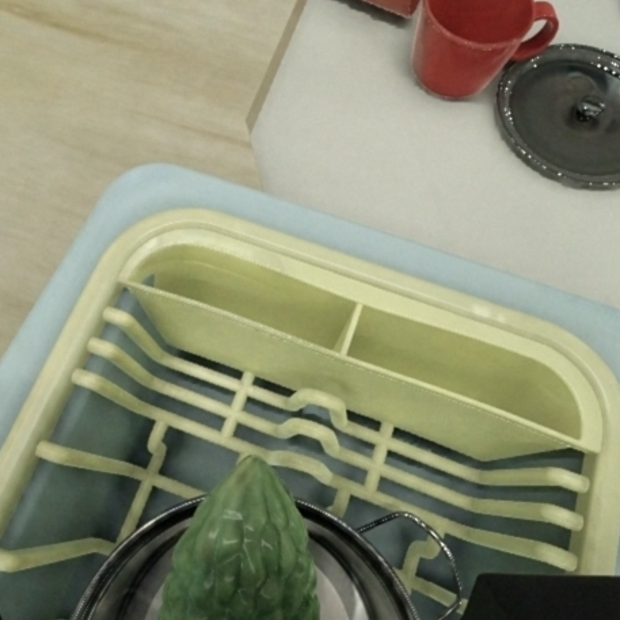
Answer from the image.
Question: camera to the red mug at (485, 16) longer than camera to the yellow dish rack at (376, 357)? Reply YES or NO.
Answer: YES

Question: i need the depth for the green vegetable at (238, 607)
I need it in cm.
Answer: About 10.2 cm

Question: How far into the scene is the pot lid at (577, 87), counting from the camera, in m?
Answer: About 0.304 m

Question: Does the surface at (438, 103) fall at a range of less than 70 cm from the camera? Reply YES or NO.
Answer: YES

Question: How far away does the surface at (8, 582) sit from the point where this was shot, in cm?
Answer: About 11.3 cm

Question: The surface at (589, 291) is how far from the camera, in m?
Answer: About 0.261 m

